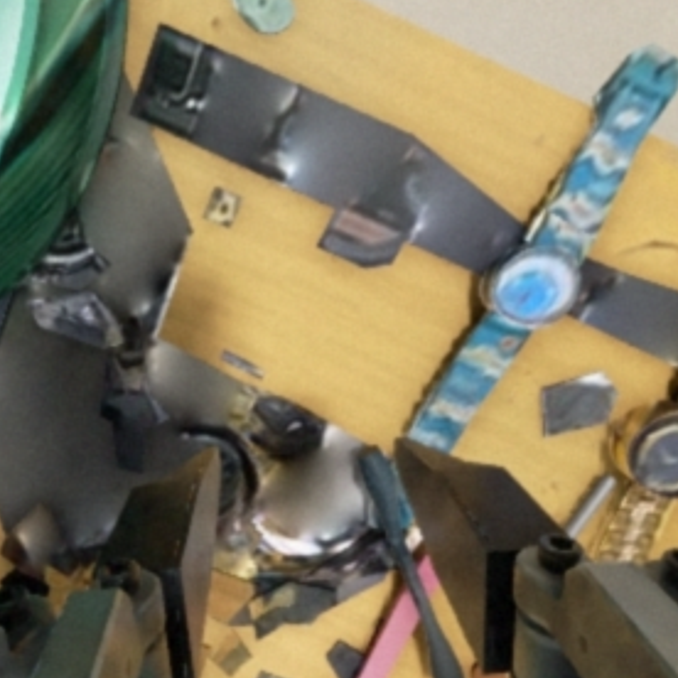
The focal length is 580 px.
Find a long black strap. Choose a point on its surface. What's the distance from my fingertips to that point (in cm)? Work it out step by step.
Where the fingertips would meet: pixel (306, 453), depth ≈ 14.0 cm
Long black strap: pixel (192, 97), depth ≈ 19.1 cm
Ahead = object depth - fingertip depth = 19.1 - 14.0 = 5.1 cm
Right of the fingertips ≈ -3.3 cm
Down from the fingertips ≈ -11.0 cm
Straight-line distance = sqrt(ahead^2 + right^2 + down^2) = sqrt(5.1^2 + (-3.3)^2 + (-11.0)^2) = 12.6 cm
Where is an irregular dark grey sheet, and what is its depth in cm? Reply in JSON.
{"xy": [315, 504], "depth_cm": 22.9}
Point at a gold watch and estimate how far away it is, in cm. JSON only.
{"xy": [657, 455], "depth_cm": 20.5}
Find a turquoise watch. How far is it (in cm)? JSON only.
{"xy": [512, 291], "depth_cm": 19.1}
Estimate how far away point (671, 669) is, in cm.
4.7
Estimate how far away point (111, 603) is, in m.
0.060
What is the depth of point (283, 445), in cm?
21.9
